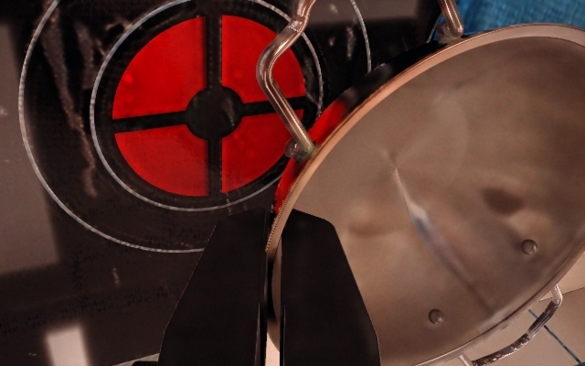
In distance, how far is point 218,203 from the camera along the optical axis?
6.45 inches

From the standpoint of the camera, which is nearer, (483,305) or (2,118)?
(2,118)

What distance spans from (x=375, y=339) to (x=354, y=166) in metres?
0.064

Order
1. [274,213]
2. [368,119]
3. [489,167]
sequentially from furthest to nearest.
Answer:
[489,167] → [368,119] → [274,213]

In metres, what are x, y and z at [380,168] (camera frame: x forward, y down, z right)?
(0.151, -0.004, 0.023)

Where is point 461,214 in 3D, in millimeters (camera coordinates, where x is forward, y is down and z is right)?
(170, 9, 50)

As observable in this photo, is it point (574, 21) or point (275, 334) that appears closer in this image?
point (275, 334)

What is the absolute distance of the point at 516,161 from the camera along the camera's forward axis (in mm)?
160

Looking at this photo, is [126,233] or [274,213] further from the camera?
[126,233]

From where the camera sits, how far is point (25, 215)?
0.142m

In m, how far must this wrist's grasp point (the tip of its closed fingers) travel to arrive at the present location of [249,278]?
0.027

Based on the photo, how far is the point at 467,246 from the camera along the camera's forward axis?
17.1 centimetres

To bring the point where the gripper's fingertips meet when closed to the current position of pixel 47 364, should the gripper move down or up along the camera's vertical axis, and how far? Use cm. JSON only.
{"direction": "down", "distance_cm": 4.1}

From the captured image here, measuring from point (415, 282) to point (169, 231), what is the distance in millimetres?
74

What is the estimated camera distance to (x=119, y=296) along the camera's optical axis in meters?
0.168

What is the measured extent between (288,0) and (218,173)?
0.164 ft

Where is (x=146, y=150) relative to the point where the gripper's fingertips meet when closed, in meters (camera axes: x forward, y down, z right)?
(0.016, -0.022, -0.033)

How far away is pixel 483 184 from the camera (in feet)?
0.545

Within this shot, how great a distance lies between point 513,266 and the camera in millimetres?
167

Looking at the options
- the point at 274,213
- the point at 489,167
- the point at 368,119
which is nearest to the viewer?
the point at 274,213

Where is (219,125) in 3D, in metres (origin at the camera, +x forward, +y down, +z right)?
(0.150, -0.015, -0.019)

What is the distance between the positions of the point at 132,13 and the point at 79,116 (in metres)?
0.028

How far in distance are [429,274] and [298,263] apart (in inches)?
3.06

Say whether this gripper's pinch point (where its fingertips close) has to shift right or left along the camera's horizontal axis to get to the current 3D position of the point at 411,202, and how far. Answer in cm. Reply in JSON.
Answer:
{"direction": "right", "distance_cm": 3.8}

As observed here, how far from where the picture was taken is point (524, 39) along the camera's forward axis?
4.76 inches

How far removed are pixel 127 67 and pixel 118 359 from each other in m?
0.099

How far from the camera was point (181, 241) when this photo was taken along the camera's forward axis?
0.545 ft
